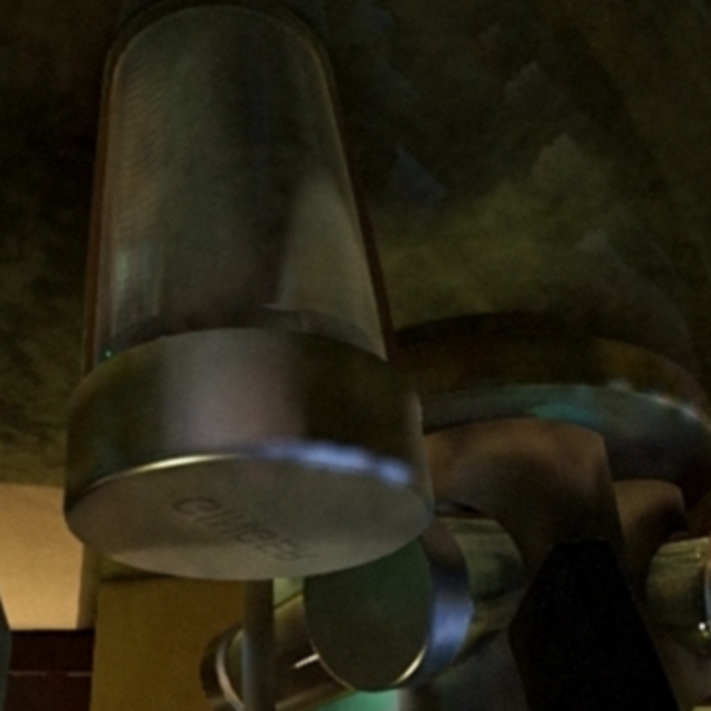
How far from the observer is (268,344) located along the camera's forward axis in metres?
0.075

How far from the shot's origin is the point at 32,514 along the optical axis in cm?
29.5

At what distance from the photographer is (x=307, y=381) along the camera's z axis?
0.244ft

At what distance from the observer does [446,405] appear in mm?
191

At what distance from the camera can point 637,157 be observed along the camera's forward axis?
15.7 centimetres

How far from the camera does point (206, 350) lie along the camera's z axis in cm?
7.4

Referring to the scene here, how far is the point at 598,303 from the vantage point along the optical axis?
20.2 centimetres

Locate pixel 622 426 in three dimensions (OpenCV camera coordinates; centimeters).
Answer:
(7.8, 1.9, 20.9)

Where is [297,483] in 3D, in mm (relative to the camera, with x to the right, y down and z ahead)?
(-6, 13, 75)

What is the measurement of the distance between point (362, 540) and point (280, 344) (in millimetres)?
30

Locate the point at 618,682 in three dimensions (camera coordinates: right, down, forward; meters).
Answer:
(0.029, 0.033, 0.070)

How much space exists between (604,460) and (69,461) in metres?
0.166

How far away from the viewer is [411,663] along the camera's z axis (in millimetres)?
154

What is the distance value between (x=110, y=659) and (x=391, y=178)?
0.299m

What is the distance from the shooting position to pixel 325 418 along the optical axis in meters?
0.073
